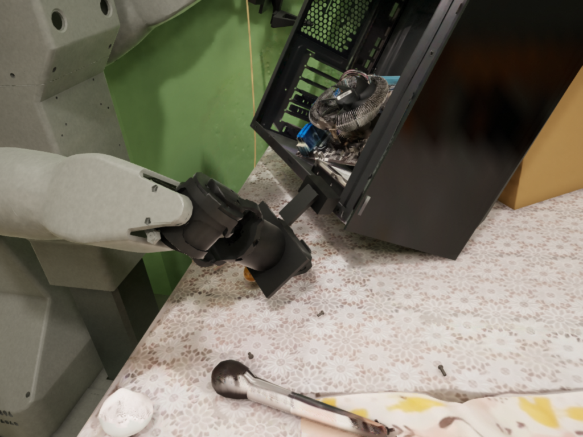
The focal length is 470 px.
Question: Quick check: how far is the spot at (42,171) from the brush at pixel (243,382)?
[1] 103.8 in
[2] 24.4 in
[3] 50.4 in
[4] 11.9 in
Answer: [4]

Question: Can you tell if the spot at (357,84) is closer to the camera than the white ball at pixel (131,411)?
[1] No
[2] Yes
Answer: [1]

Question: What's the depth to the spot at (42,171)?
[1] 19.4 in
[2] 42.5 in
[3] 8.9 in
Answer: [1]

